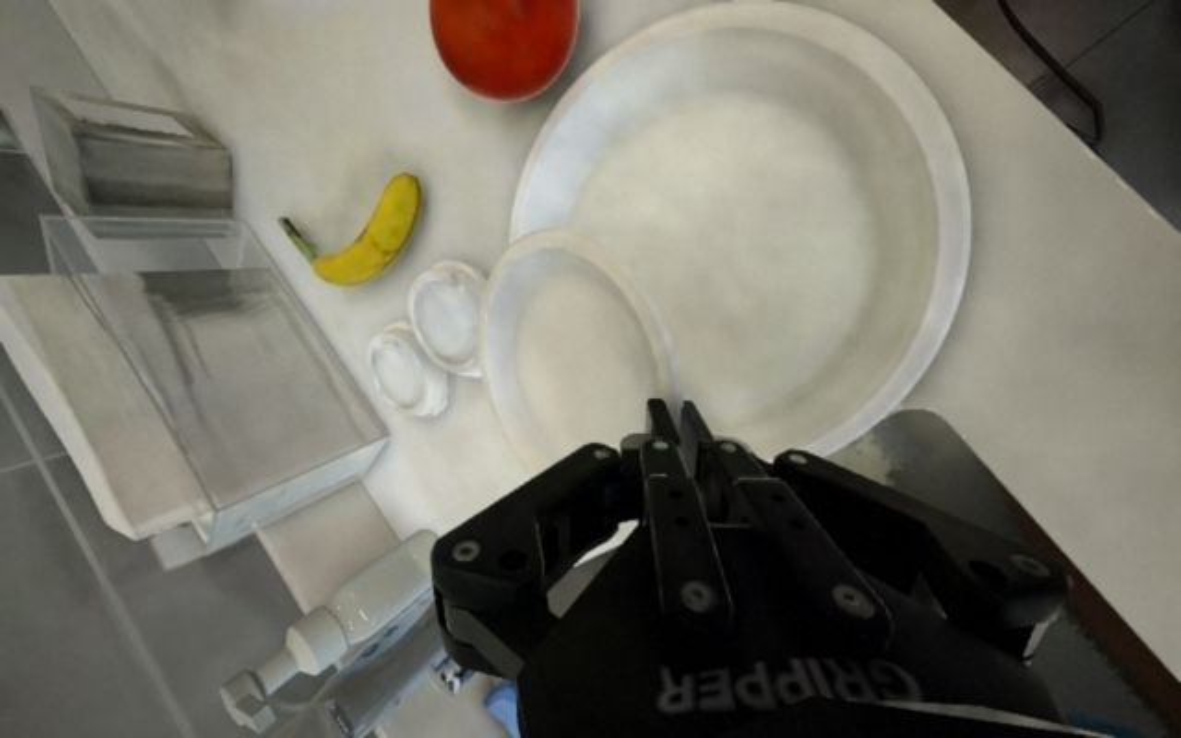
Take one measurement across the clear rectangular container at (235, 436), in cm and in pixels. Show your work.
Actual size: about 32.1 cm
Edges: (148, 217), (303, 507)
Size in pixels = sqrt((303 - 148)^2 + (507 - 217)^2) = 329 px
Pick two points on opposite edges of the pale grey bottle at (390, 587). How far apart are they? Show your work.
Actual size: about 5.2 cm
Edges: (372, 562), (405, 607)
Size in pixels = sqrt((405 - 372)^2 + (607 - 562)^2) = 56 px
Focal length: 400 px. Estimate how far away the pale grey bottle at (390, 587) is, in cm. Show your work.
Depth = focal length * actual size / size in pixels = 400 * 5.2 / 56 = 37.1 cm
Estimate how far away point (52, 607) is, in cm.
31.3
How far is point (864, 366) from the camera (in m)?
0.179
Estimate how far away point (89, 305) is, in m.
0.332
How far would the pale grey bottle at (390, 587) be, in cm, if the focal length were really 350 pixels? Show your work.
Depth = focal length * actual size / size in pixels = 350 * 5.2 / 56 = 32.5 cm
